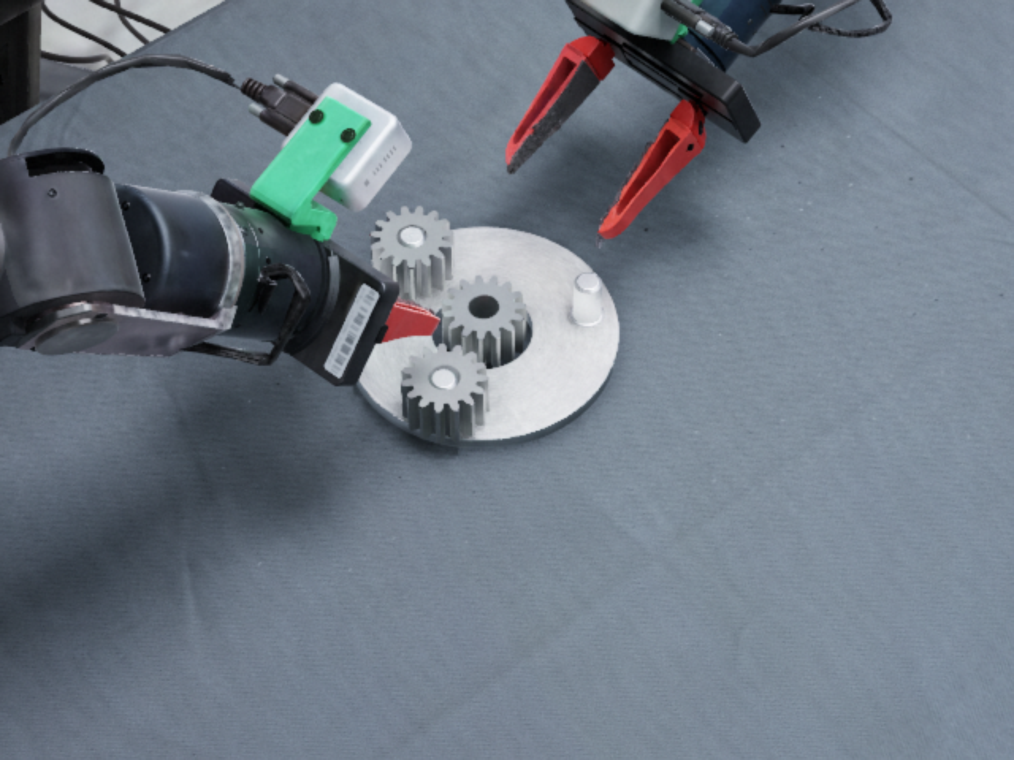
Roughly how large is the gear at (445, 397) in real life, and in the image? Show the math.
Physical size ≈ 4.6 cm
Edge pixels: (445, 343), (445, 439)
Size in pixels = 439 − 343 = 96 px
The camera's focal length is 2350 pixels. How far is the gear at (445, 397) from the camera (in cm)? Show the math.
Depth = focal length × physical size / size in pixels = 2350 × 4.6 / 96 = 112.6 cm
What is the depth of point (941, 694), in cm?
106.0
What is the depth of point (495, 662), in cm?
107.1
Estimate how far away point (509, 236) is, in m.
1.218
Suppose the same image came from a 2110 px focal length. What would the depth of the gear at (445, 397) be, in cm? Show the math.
Depth = focal length × physical size / size in pixels = 2110 × 4.6 / 96 = 101.1 cm
